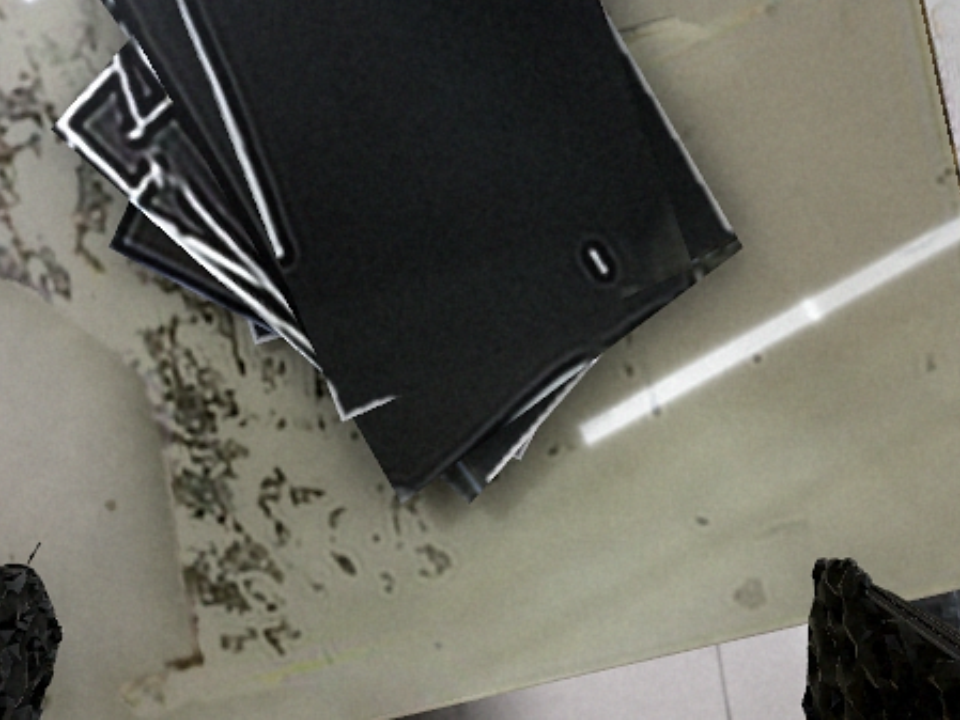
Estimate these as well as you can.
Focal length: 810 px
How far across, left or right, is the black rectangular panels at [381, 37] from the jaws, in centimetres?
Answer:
left by 1.0 centimetres
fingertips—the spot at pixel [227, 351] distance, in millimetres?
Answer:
93 millimetres
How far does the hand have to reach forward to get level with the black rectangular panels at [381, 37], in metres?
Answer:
0.092 metres
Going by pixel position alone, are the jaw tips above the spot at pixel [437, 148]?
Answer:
no
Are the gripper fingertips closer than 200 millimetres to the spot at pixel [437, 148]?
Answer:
yes
